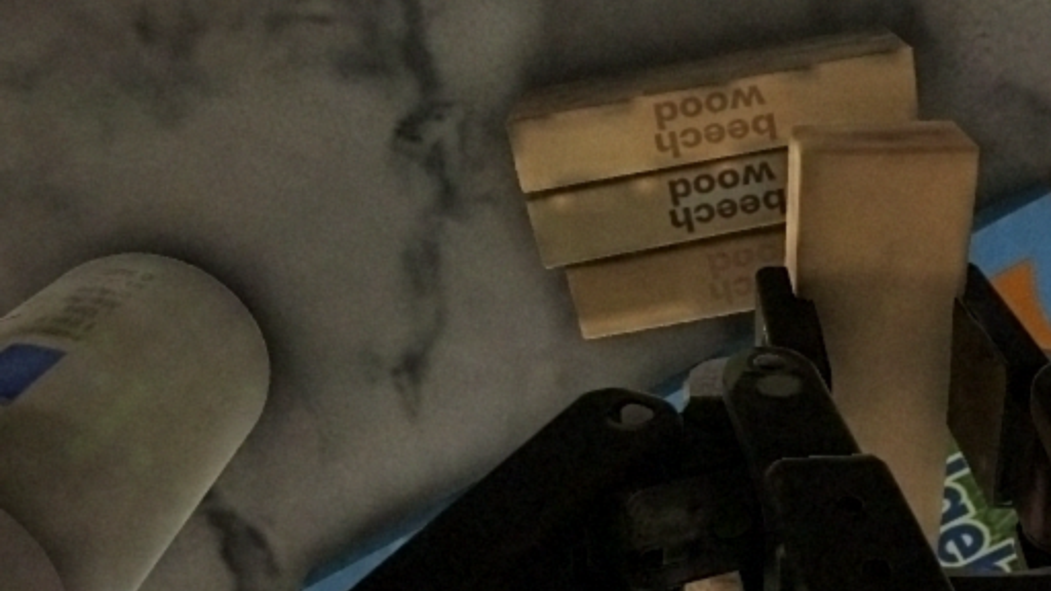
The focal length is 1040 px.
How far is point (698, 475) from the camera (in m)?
0.118
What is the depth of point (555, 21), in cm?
21.0
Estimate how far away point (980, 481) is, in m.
0.144
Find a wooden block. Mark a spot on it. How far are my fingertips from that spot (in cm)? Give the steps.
Where the fingertips would meet: pixel (861, 319), depth ≈ 17.0 cm
Wooden block: pixel (698, 126), depth ≈ 19.1 cm
Forward = object depth − fingertip depth = 19.1 − 17.0 = 2.1 cm
Right of the fingertips ≈ -2.6 cm
Down from the fingertips ≈ -3.4 cm
Total distance = √(forward² + right² + down²) = √(2.1² + (-2.6)² + (-3.4)²) = 4.8 cm
